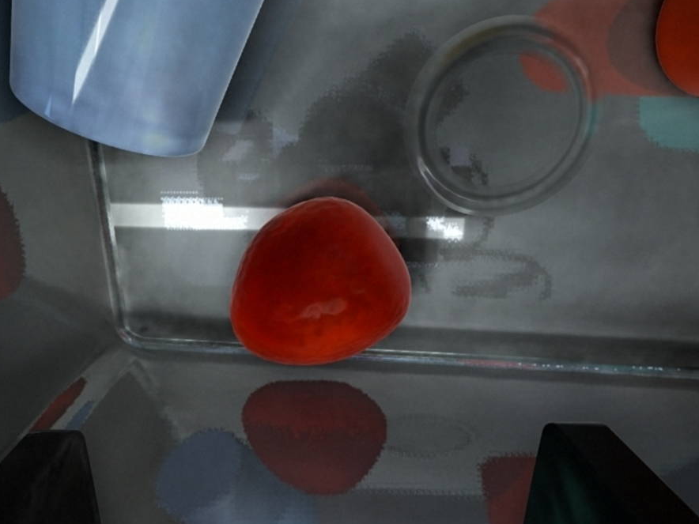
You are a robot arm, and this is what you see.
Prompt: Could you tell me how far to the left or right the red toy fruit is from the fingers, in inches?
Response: 0.3 inches right.

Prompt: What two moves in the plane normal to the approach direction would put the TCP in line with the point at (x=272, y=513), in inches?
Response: I'd say 0.3 inches left and 1.0 inches down.

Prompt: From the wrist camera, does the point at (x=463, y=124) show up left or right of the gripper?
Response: I'd say right.

